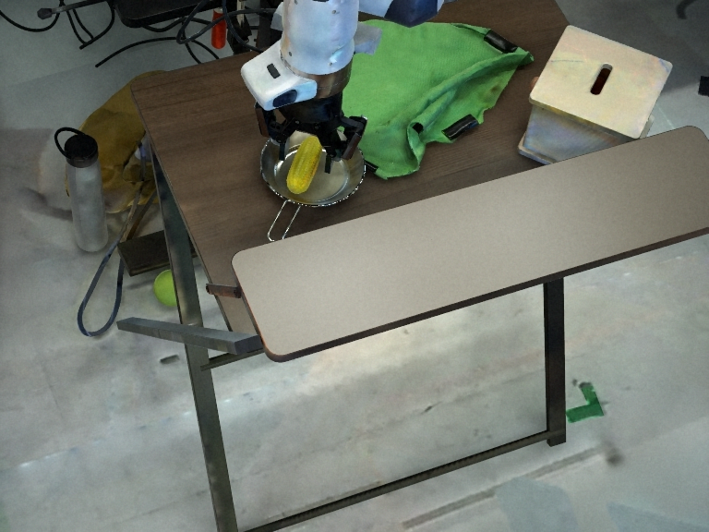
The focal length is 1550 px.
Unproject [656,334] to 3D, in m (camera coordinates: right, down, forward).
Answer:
(0.540, 0.123, 2.763)

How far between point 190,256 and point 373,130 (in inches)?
13.06

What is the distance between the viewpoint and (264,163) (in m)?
2.006

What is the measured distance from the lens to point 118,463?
254.3cm

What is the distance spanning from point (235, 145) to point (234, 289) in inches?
13.02

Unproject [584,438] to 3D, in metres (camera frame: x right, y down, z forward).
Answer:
(0.392, 0.293, 2.634)

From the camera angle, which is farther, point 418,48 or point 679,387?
point 679,387

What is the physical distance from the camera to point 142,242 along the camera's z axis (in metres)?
2.732

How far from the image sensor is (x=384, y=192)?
6.621 feet

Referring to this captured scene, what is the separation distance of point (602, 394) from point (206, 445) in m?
0.744

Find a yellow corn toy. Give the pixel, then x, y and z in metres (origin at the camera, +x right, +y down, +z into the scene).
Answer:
(311,157), at (-0.056, -0.140, 1.999)

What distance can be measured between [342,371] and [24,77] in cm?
88.5

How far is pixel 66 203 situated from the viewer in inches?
111.34

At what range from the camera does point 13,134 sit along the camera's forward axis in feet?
9.542

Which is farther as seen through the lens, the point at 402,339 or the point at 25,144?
the point at 25,144

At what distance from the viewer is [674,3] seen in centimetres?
323.0

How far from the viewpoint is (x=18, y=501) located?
249.1cm

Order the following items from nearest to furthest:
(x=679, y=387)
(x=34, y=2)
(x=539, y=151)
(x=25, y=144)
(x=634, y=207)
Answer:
(x=634, y=207) < (x=539, y=151) < (x=679, y=387) < (x=25, y=144) < (x=34, y=2)

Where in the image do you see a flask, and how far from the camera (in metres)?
[95, 223], 2.701 metres

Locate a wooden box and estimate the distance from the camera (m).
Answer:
[572,114], 1.973 m
